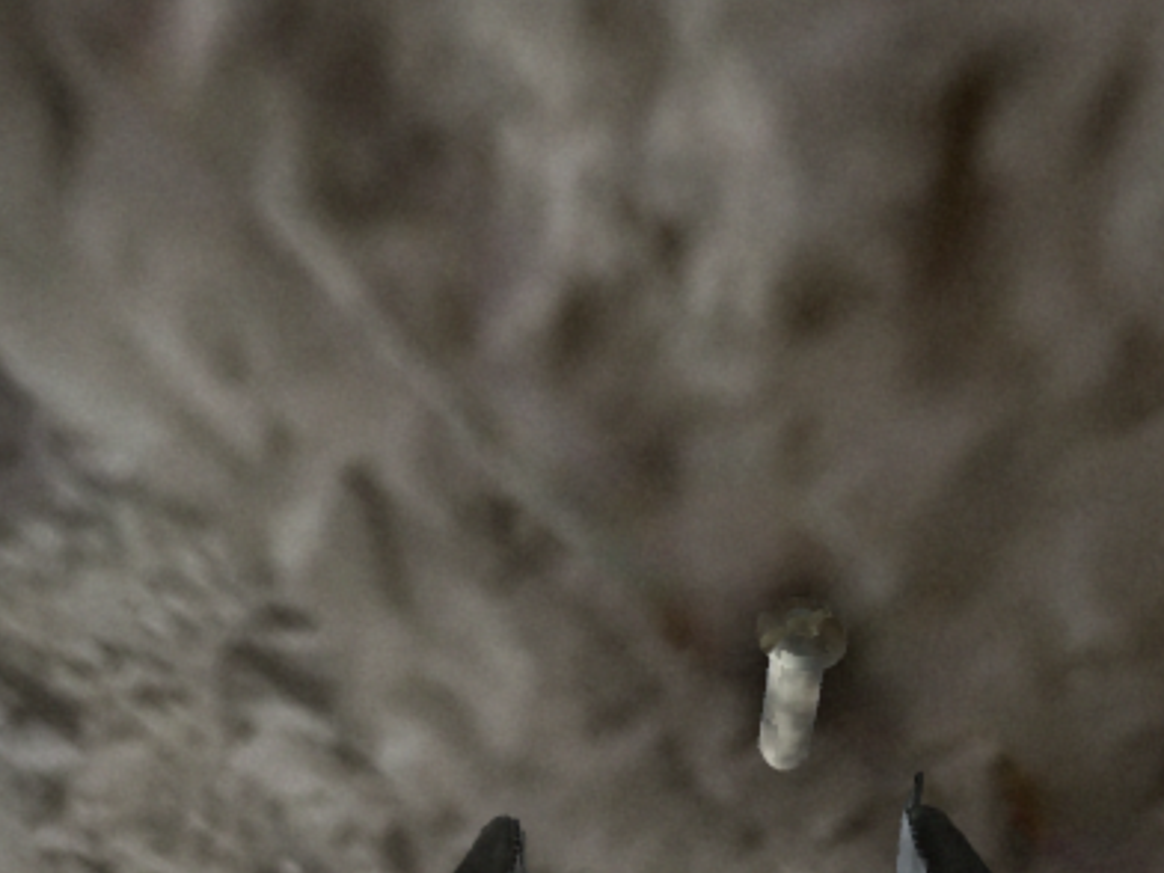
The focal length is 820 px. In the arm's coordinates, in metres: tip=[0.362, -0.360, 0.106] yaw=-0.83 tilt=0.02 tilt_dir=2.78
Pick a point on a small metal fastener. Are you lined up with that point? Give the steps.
Small metal fastener: pixel (815, 636)
Where the gripper would land: (715, 719)
Offset right in the image ~ 0.010 m
Offset up in the image ~ 0.023 m
Image right, in the arm's axes = (cos(yaw), sin(yaw)) = (cos(-0.83), sin(-0.83)) = (0.675, -0.738)
Image up, in the arm's axes = (-sin(yaw), cos(yaw)) = (0.738, 0.675)
Move = offset right * image right + offset up * image up = 0.010 * (0.675, -0.738) + 0.023 * (0.738, 0.675) = (0.024, 0.008) m
Target = tip + move = (0.362, -0.360) + (0.024, 0.008) = (0.386, -0.352) m
Distance to move = sqrt(0.024**2 + 0.008**2) = 0.025 m
Lined up (within 0.02 m)? 0.025 >= 0.02, so no
